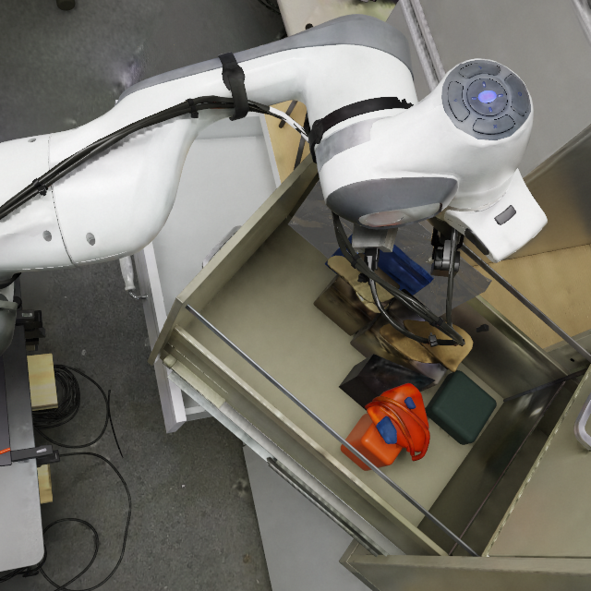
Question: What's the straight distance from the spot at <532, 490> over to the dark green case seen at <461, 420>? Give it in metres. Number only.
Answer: 0.323

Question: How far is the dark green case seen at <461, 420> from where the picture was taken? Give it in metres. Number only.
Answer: 1.133

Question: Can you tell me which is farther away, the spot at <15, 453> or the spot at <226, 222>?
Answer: spot at <226, 222>

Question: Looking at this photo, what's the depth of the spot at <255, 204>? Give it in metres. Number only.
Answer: 1.501

